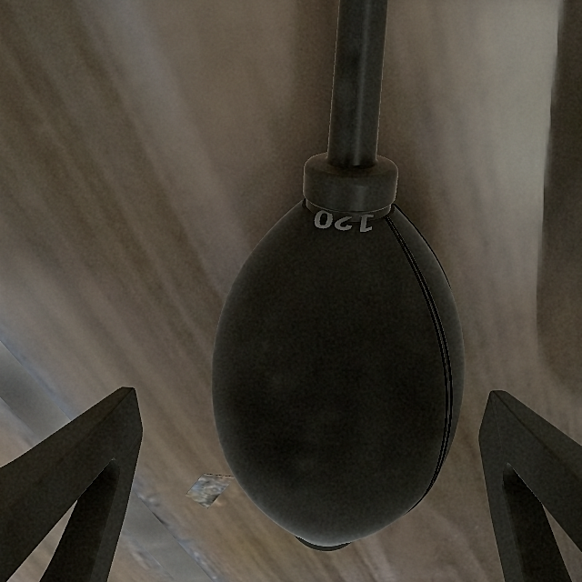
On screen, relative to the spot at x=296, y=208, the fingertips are lower.
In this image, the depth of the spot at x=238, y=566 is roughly 22.1 centimetres.
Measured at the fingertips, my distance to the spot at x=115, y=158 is 6.9 centimetres.
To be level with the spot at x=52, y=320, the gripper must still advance 3.2 centimetres.
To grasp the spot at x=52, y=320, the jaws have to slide left.
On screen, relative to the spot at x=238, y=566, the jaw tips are higher.
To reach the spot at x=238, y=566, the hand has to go left.
